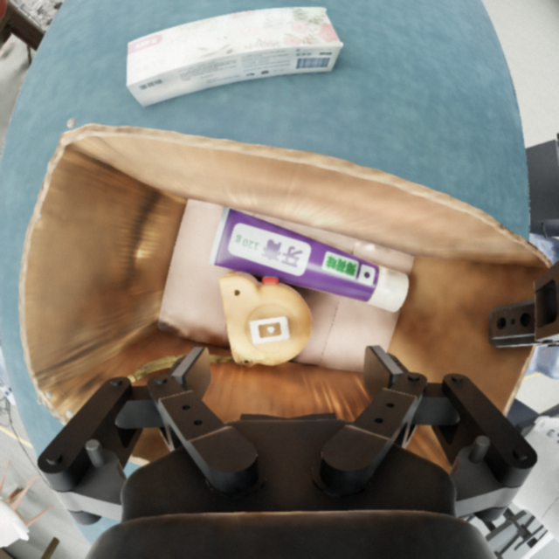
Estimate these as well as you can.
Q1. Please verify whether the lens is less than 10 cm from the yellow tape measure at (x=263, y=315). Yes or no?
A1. No.

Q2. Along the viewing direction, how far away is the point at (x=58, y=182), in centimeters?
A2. Roughly 7.8 cm.

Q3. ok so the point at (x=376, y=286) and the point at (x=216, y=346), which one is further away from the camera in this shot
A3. The point at (x=216, y=346).

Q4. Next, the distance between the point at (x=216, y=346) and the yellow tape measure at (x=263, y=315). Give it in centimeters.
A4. Roughly 7.0 cm.

